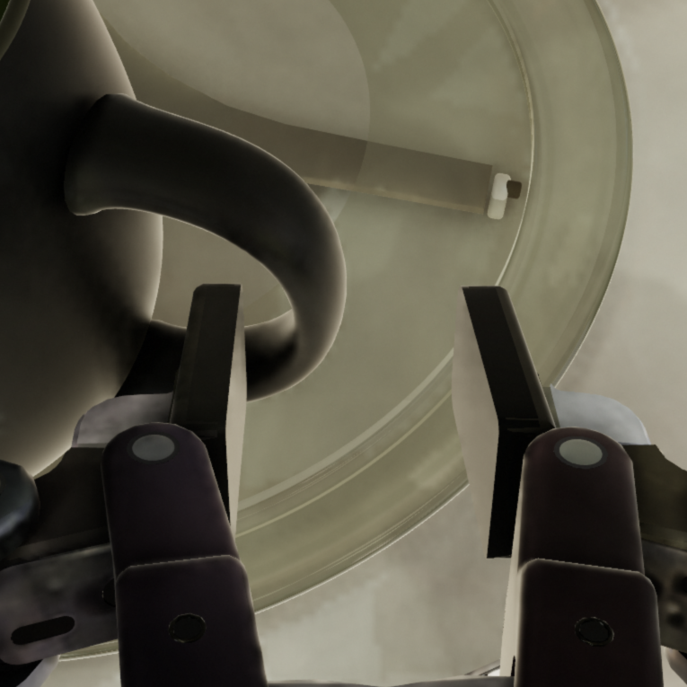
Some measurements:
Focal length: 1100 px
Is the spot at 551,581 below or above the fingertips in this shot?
below
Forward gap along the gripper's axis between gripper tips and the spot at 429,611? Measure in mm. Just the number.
13
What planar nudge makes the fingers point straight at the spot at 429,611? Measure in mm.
right by 17, down by 72
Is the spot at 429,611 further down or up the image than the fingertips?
down
